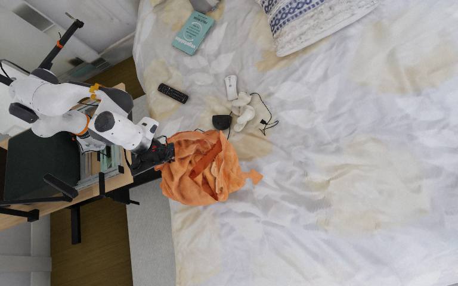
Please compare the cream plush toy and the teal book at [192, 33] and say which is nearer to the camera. The cream plush toy.
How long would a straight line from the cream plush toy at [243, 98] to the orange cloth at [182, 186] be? 2 feet.
